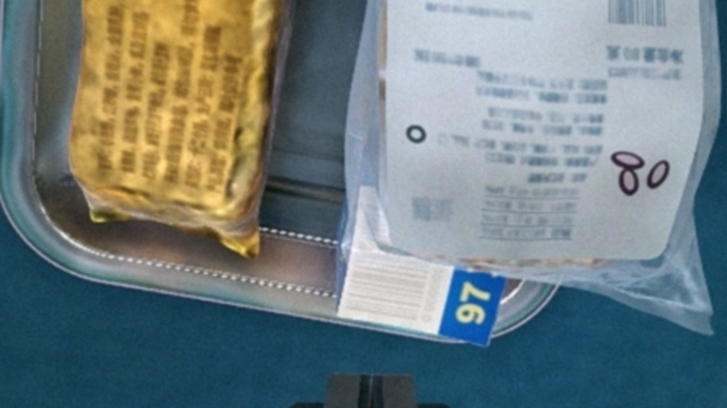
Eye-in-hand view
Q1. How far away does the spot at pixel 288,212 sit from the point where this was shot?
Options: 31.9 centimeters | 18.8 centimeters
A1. 31.9 centimeters

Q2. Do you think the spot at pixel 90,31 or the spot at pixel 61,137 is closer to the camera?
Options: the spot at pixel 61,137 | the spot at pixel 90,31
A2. the spot at pixel 90,31

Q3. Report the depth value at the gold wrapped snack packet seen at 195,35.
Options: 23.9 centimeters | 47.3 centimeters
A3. 23.9 centimeters

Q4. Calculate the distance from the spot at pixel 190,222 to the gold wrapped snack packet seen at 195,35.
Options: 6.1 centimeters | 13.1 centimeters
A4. 6.1 centimeters

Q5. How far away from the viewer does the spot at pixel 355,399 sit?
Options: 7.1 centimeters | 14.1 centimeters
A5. 14.1 centimeters

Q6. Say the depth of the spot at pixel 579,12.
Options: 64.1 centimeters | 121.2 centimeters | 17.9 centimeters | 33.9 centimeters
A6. 17.9 centimeters

